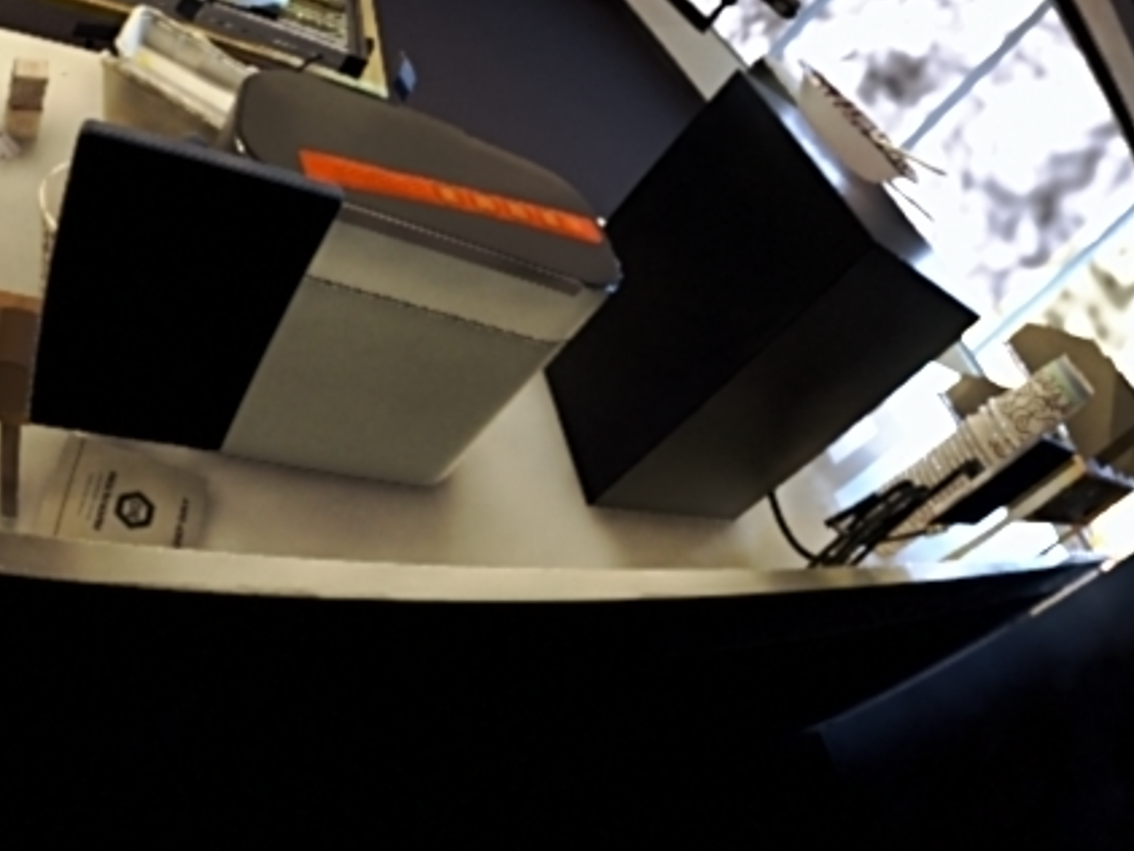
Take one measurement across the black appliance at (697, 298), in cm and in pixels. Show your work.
Real span ~ 29.5 cm
Endpoints: (619, 202), (821, 452)
Apparent span = sqrt((821 - 619)**2 + (452 - 202)**2) = 321 px
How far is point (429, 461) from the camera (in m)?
0.54
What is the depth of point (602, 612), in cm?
46.9
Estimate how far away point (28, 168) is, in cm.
49.7
